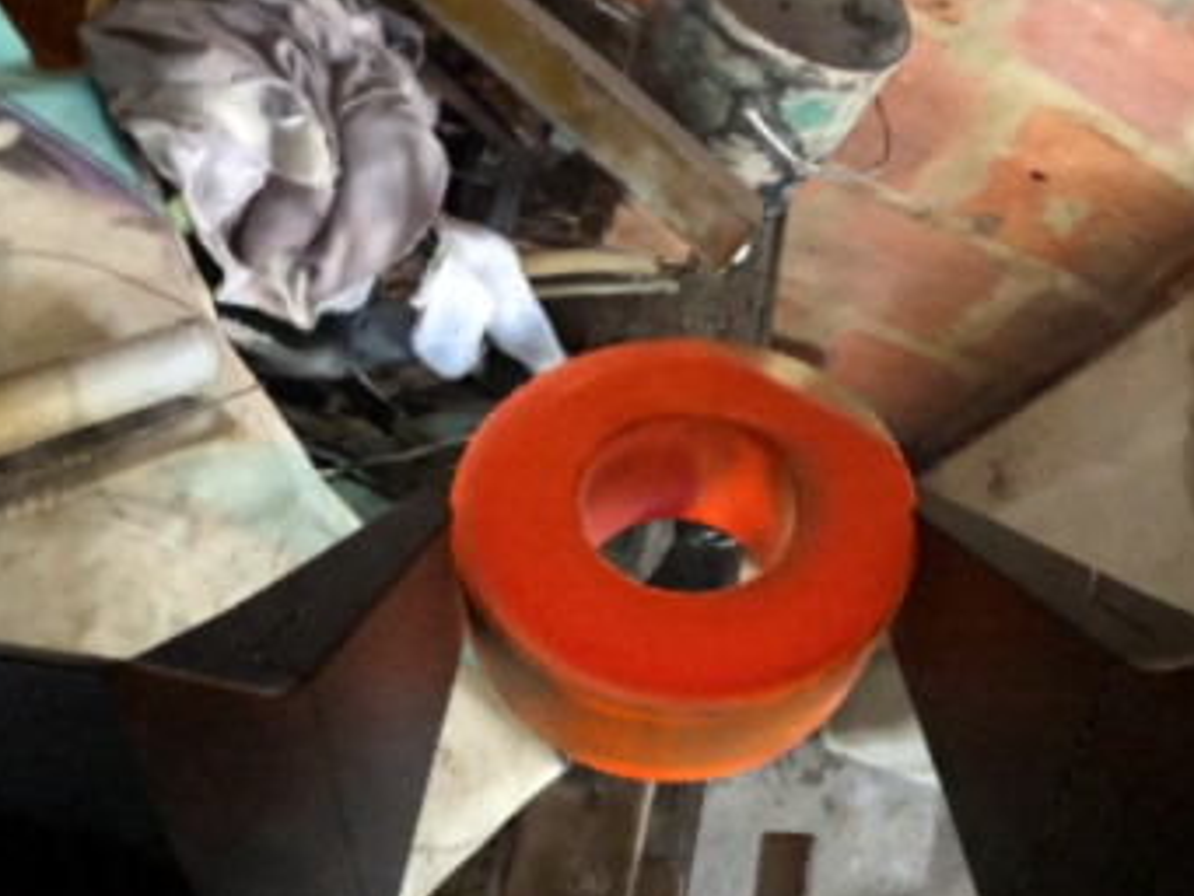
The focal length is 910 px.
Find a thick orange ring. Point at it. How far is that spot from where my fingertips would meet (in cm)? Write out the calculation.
Where the fingertips would meet: at (657, 522), depth ≈ 11.3 cm
Thick orange ring: at (540, 453), depth ≈ 10.4 cm
Ahead = object depth − fingertip depth = 10.4 − 11.3 = -0.9 cm
Right of the fingertips ≈ -1.4 cm
Down from the fingertips ≈ -0.9 cm
Distance = √(ahead² + right² + down²) = √((-0.9)² + (-1.4)² + (-0.9)²) = 1.9 cm
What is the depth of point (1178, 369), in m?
0.740
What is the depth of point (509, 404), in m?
0.110
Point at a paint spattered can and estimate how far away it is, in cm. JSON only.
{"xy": [730, 19], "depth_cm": 48.0}
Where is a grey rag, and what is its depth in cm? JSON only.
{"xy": [274, 1], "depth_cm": 39.9}
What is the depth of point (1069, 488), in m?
0.867
